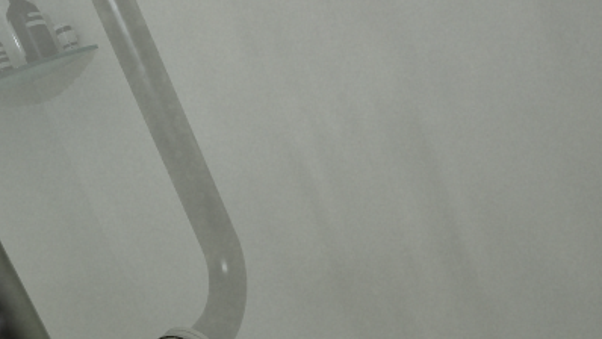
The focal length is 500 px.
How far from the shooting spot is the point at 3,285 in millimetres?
131

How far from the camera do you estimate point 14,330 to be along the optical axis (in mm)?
131

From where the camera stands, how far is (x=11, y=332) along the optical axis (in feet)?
0.428

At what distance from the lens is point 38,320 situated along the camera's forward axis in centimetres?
13.9
